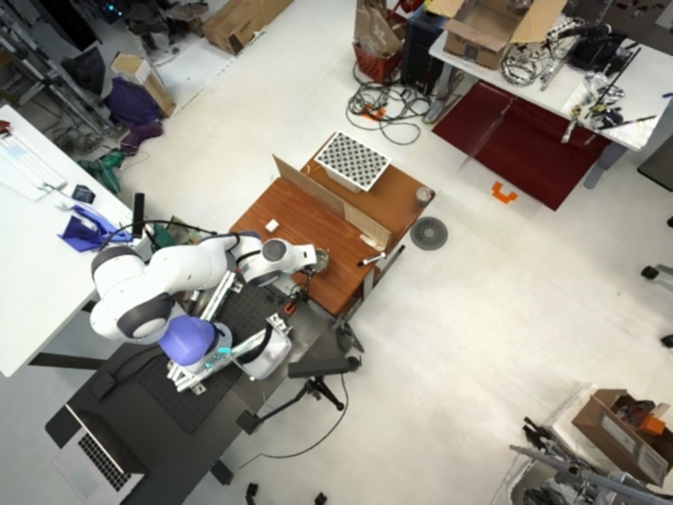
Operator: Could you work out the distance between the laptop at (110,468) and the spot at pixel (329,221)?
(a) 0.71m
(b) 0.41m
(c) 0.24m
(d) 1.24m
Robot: d
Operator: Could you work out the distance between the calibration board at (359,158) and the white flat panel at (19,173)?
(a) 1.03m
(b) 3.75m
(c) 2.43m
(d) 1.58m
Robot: d
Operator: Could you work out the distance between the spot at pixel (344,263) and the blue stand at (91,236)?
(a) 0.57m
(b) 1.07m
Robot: b
